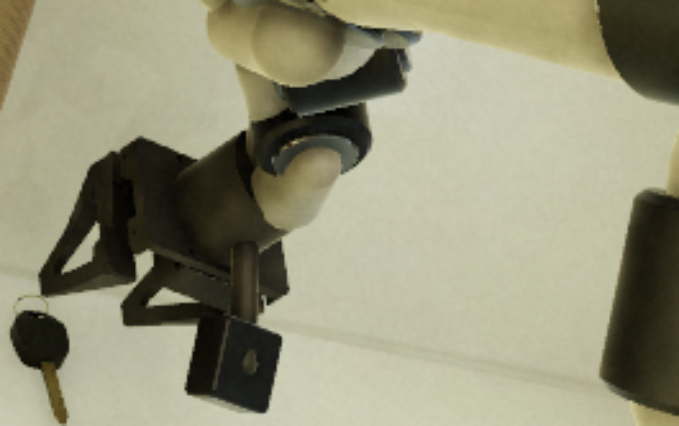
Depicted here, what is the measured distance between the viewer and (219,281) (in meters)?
1.46

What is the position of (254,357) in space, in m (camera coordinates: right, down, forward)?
(-0.042, 0.072, 1.414)

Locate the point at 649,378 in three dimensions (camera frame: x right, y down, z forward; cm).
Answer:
(9.2, 4.9, 84.4)

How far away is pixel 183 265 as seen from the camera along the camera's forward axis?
144.4 centimetres

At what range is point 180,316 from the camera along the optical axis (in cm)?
150.7

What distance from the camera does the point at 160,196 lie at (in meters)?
1.44

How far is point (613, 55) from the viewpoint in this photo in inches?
34.79

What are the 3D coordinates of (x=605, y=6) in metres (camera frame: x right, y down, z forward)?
(0.082, -0.063, 0.875)

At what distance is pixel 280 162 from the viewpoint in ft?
4.52

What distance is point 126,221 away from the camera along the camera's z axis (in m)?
1.45

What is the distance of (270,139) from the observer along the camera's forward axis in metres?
1.37

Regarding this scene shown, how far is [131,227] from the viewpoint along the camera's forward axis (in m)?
1.43
